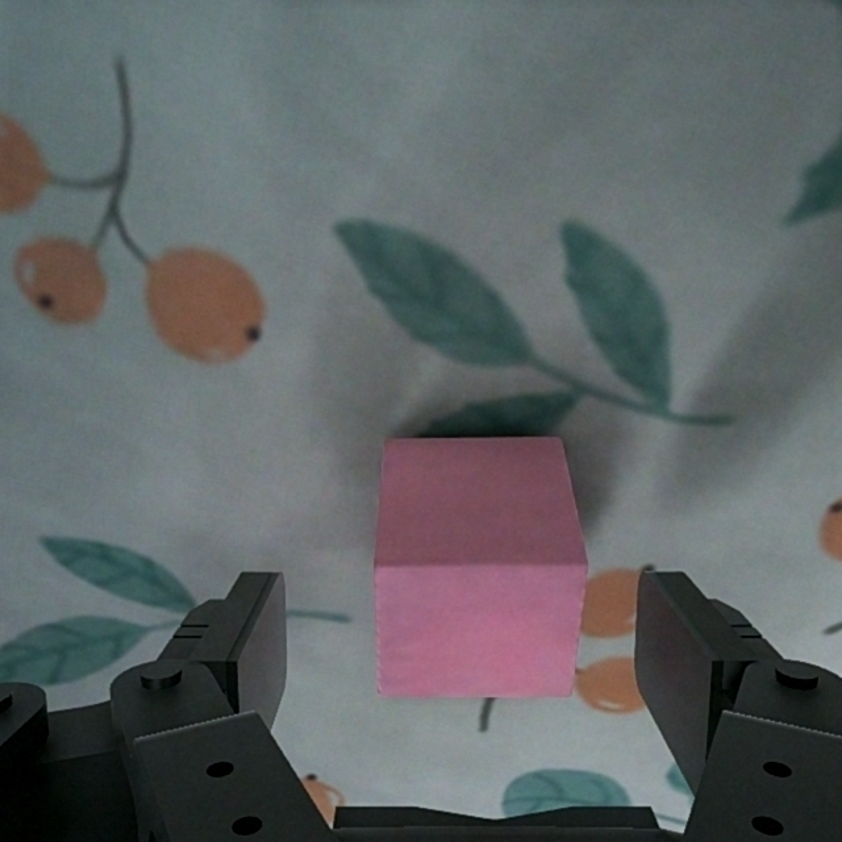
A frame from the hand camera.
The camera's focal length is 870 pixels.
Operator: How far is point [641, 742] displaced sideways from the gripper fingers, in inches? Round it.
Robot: Should be 2 inches to the right.
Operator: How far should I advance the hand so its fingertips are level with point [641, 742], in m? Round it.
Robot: Approximately 0.06 metres.
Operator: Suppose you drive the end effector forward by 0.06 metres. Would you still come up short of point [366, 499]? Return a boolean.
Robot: false
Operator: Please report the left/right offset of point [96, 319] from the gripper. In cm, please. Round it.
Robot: Should be 7 centimetres to the left.
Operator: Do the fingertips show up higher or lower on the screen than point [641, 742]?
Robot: The fingertips are higher in the picture.
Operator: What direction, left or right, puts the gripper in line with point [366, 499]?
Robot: Hmm, left.
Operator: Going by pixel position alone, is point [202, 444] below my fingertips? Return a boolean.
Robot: False.
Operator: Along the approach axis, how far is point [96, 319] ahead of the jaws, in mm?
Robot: Something like 15 millimetres.
